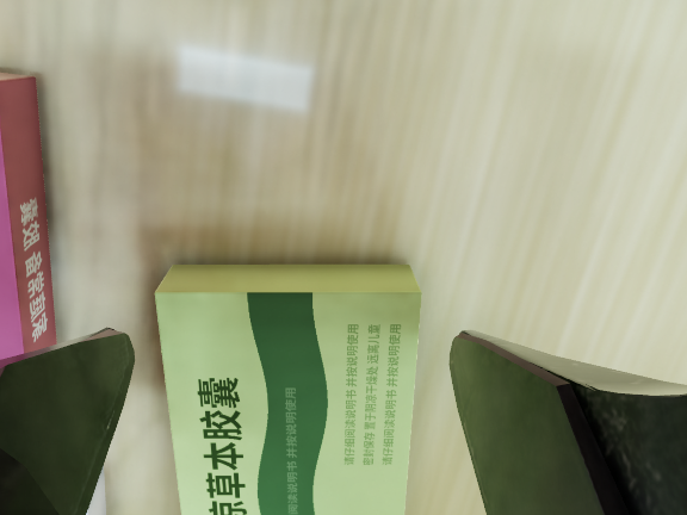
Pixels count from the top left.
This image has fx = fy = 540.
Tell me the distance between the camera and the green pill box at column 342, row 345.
0.150 metres.
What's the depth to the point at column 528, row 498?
0.094 metres.
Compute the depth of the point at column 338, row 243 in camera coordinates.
0.161 metres.
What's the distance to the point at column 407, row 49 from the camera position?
0.142 metres.
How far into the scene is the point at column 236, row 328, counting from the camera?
0.147 metres.
